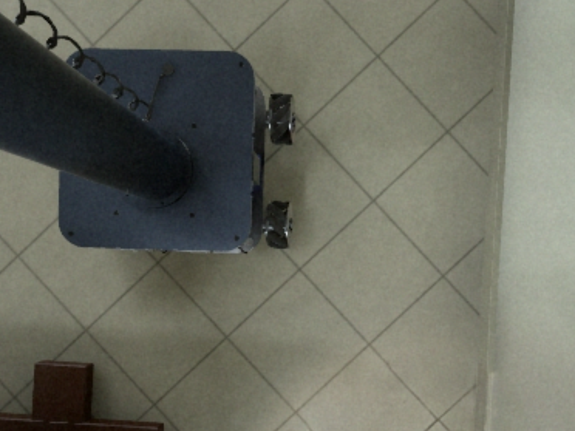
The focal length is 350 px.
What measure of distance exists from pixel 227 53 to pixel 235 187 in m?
0.33

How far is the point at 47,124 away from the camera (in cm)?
52.8

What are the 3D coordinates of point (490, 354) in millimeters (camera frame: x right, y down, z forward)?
(611, 415, 930)

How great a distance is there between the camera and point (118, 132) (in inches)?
25.79

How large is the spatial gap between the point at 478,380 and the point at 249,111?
3.374ft

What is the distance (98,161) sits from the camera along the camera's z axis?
0.65m

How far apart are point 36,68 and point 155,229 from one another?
1.527 feet

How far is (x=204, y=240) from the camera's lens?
891mm

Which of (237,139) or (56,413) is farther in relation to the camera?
(56,413)

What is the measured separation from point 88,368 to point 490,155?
4.742ft

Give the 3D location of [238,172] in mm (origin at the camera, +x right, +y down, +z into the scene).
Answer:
(-110, -98, 903)

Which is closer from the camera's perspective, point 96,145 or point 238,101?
point 96,145

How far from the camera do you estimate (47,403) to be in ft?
3.71

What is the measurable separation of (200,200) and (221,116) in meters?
0.21

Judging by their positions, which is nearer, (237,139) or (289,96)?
(237,139)

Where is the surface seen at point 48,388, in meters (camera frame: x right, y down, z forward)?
(-0.744, 0.555, 1.136)

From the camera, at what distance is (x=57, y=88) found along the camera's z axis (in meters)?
0.53

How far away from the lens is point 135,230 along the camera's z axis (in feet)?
3.01

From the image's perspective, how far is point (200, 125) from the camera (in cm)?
93.3

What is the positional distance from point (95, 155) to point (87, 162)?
20mm

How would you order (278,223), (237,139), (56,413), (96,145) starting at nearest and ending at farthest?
1. (96,145)
2. (237,139)
3. (278,223)
4. (56,413)

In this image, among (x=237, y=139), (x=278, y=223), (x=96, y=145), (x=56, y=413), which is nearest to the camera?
(x=96, y=145)

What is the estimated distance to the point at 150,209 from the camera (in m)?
0.92
